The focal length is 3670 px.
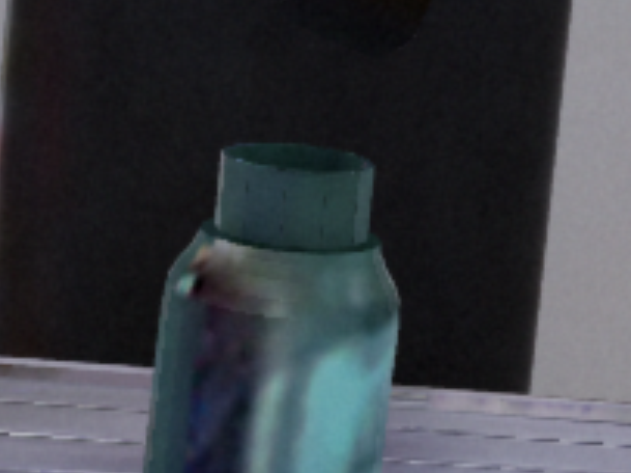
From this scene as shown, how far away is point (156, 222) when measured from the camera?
1.156 meters

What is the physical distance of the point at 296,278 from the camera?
0.799 m

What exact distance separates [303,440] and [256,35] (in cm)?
36.0

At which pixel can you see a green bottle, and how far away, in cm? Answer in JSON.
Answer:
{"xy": [306, 256], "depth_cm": 79.9}

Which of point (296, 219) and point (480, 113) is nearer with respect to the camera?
point (296, 219)

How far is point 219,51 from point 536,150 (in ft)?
0.353

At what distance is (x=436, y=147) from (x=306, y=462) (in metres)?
0.365

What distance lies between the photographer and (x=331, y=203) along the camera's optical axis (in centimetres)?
80.2

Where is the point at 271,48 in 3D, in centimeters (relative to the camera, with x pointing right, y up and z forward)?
(-1.4, 5.9, 114.9)

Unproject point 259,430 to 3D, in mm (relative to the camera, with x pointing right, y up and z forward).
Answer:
(-12, -42, 802)

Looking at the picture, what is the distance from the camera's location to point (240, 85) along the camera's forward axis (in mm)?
1150

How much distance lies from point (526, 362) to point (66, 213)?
0.159 metres

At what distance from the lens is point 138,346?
3.818ft

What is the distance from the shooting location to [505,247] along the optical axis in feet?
3.841

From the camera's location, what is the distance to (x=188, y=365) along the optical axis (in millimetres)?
806

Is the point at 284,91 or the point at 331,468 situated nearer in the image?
the point at 331,468

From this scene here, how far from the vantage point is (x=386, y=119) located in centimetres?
115.6

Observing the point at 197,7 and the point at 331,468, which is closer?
the point at 331,468
